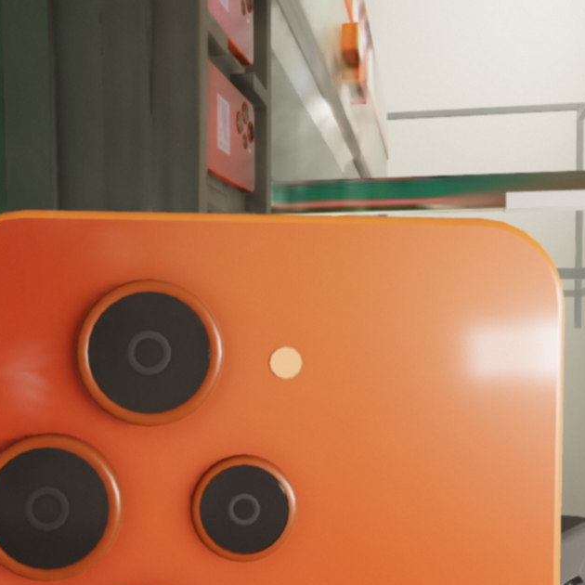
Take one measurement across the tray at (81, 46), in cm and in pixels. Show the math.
Physical size ≈ 3.2 cm
Edges: (57, 105), (103, 104)
Size in pixels = sqrt((103 - 57)^2 + (105 - 104)^2) = 46 px
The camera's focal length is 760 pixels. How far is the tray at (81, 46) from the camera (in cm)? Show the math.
Depth = focal length * physical size / size in pixels = 760 * 3.2 / 46 = 52.9 cm
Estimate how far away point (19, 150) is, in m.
0.506
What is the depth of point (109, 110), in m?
0.502
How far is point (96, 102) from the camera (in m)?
0.503
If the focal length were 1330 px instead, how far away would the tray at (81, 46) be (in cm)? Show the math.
Depth = focal length * physical size / size in pixels = 1330 * 3.2 / 46 = 92.5 cm
